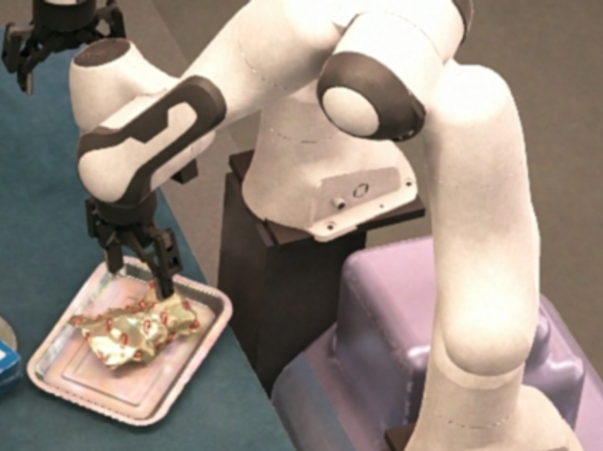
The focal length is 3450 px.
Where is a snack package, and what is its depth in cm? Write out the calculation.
Position in the image: (150, 323)
Opposite edges: (126, 305), (151, 360)
Size in pixels = √((151 - 126)² + (360 - 305)²) = 60 px
True size ≈ 7.7 cm
Distance from the camera = focal length × true size / size in pixels = 3450 × 7.7 / 60 = 442.8 cm
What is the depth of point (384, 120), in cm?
361.8
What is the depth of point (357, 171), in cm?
435.2
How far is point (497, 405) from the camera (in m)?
3.960
